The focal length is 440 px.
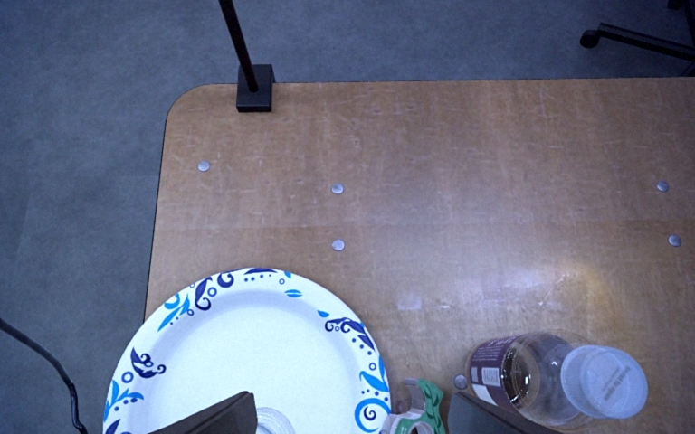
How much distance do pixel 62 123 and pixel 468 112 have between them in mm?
1321

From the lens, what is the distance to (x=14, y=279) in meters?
1.182

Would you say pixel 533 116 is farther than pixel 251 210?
Yes

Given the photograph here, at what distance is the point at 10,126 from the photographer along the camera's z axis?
1334 mm

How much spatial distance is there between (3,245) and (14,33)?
2.426 ft

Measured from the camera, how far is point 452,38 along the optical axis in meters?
1.456

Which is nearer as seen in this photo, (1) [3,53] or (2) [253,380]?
(2) [253,380]

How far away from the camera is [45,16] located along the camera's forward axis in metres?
1.468

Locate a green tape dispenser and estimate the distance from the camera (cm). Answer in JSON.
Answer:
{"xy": [419, 403], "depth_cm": 40.3}

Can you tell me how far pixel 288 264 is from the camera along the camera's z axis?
1.483 ft

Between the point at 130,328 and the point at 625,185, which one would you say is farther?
the point at 130,328

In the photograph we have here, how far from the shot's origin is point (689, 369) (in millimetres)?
423

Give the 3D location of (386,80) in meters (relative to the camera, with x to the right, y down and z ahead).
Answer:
(0.127, -0.441, 1.401)

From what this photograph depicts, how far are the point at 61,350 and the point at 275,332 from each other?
99.4cm

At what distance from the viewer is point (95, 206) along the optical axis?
1252 mm

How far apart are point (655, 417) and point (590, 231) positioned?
18.5cm

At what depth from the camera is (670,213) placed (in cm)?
47.4

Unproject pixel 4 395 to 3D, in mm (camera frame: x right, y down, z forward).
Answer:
(-857, 447, 1089)

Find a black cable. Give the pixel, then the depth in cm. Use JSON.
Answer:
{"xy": [66, 379], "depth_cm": 24.5}
